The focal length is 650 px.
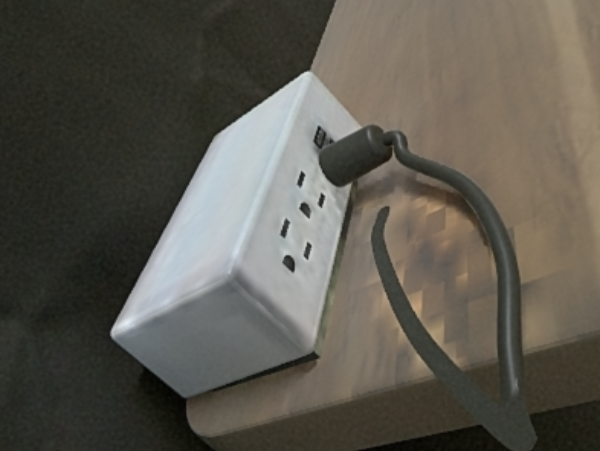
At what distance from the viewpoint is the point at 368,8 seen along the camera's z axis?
0.489 metres

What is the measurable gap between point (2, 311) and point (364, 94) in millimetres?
230

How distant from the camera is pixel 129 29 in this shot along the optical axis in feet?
1.047

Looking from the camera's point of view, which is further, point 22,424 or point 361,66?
point 361,66

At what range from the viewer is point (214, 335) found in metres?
0.230

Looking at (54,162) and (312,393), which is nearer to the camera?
(312,393)

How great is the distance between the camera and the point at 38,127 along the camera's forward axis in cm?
25.7

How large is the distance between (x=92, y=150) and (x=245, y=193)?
0.253 ft

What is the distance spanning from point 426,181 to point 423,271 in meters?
0.051

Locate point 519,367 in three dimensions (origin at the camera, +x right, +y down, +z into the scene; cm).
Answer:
(5.4, 3.5, 17.2)

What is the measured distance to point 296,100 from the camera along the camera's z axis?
0.948ft

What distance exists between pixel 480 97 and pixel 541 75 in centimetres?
2.7

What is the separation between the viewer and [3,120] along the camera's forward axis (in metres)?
0.244

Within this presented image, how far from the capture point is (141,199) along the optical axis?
0.967 feet

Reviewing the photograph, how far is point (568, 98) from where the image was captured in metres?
0.241

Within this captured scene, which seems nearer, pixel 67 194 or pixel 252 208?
pixel 252 208

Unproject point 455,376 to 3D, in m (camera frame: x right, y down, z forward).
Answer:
(0.041, 0.040, 0.185)

